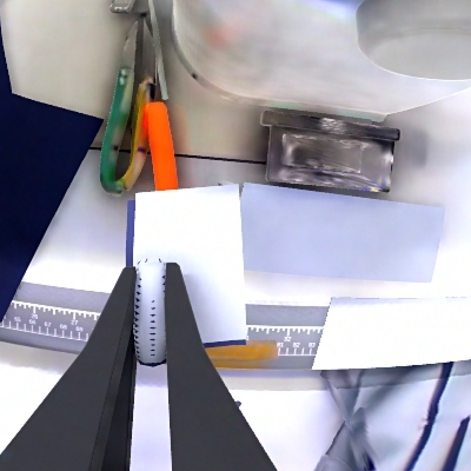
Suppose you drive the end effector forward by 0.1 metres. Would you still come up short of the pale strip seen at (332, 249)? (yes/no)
no
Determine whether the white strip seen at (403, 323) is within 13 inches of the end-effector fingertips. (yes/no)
yes
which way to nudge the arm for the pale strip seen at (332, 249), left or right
right
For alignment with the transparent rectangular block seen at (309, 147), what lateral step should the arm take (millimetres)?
78 millimetres to the right
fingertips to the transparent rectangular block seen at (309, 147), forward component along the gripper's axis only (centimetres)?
around 10.3 centimetres
